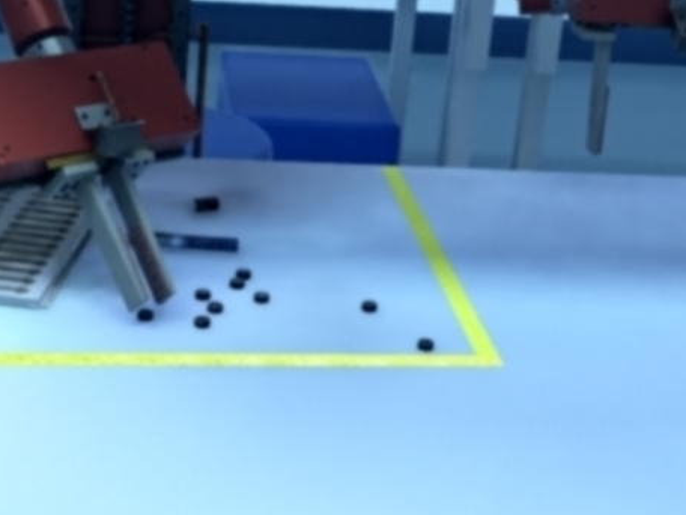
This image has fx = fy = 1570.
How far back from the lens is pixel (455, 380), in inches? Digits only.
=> 40.0
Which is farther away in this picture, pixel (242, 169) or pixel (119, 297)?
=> pixel (242, 169)
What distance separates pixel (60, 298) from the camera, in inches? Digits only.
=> 42.3
